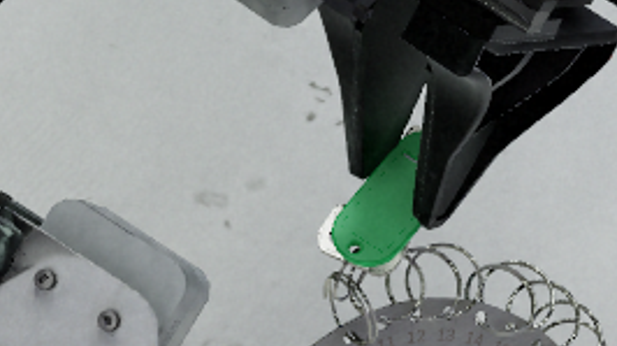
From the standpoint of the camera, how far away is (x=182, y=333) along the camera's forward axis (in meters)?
1.127

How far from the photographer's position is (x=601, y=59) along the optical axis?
1.267 metres

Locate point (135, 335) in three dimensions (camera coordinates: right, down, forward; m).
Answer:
(-0.043, 0.040, 1.107)

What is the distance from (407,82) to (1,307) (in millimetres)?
206

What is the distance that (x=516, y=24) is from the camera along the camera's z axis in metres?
1.178

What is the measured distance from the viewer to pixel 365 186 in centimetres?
129.7

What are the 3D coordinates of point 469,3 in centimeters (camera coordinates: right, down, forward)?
(4.3, -4.5, 118.8)

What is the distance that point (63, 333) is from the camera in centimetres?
111.2

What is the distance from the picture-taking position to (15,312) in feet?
3.663

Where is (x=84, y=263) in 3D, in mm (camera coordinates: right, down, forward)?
(-56, 23, 1113)

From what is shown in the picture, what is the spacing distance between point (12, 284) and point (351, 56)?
171 mm

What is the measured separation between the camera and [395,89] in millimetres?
1280

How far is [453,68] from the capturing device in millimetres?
1181

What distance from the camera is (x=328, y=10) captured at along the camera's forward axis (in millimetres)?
1242

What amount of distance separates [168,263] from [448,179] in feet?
0.602
